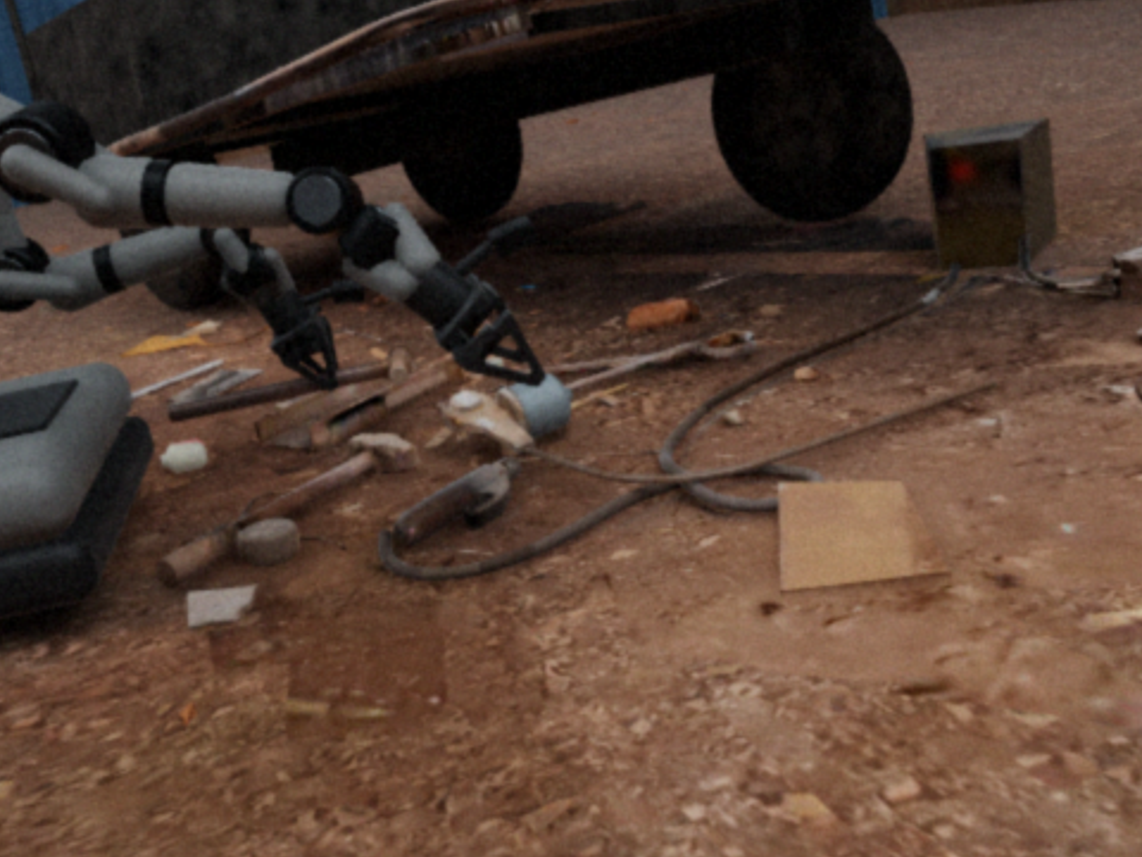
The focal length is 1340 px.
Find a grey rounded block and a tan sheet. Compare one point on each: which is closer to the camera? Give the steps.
Grey rounded block: pixel (258, 536), depth ≈ 147.6 cm
Tan sheet: pixel (814, 520), depth ≈ 130.1 cm
Comparison: 130.1 < 147.6
Closer: tan sheet
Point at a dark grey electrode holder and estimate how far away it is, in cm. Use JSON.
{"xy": [448, 505], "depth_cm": 147.8}
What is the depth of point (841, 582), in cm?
118.4
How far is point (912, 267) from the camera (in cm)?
220.7
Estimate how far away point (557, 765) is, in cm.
99.6
